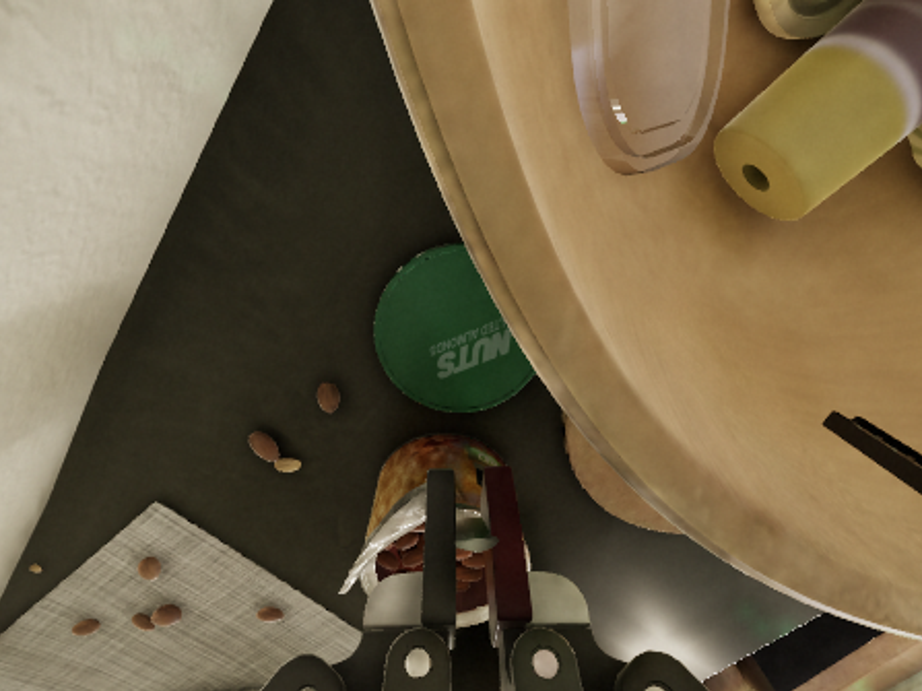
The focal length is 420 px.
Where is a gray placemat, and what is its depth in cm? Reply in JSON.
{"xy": [77, 687], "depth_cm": 34.7}
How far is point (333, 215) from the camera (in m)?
0.19
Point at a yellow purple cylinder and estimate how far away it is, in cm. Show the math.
Position in the image: (817, 124)
Opposite edges: (814, 45), (893, 146)
Apparent span = √((893 − 814)² + (146 − 45)²) = 128 px
Physical span ≈ 3.9 cm
Distance = focal length × physical span / apparent span = 420 × 3.9 / 128 = 12.8 cm
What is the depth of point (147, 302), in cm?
20.7
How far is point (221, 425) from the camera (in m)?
0.24
